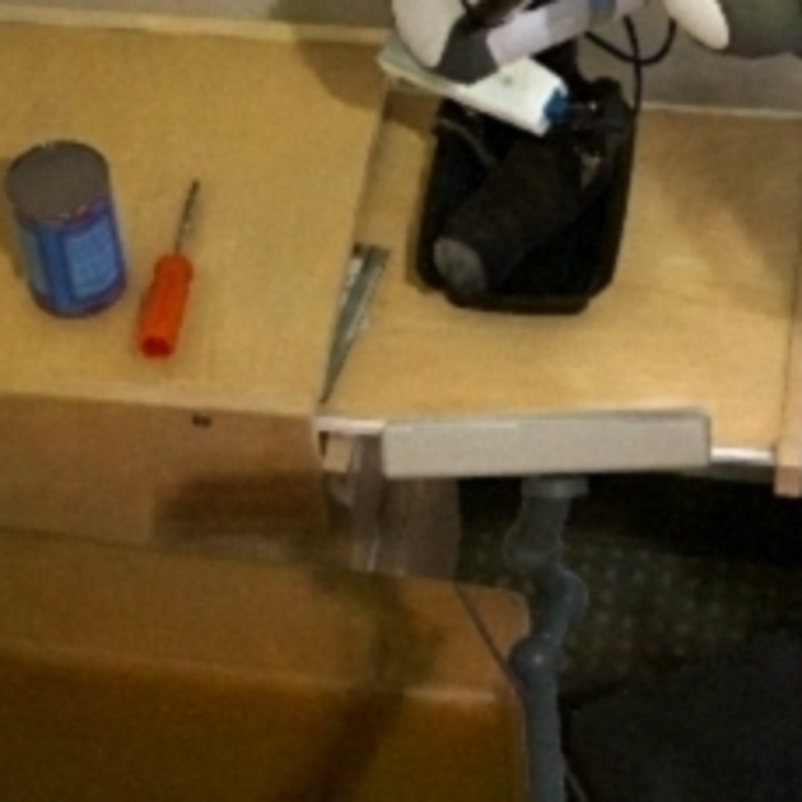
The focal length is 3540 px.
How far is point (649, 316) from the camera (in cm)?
263.6
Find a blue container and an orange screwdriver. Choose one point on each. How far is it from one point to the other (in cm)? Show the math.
Blue container: pixel (47, 208), depth ~ 253.1 cm
Orange screwdriver: pixel (166, 271), depth ~ 259.5 cm
Gap in the image plane ~ 9.0 cm
Depth gap = 259.5 - 253.1 = 6.4 cm
Distance = sqrt(gap in the image plane**2 + depth gap**2) = sqrt(9.0**2 + 6.4**2) = 11.0 cm
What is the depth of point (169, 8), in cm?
294.3
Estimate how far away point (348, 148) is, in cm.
271.0
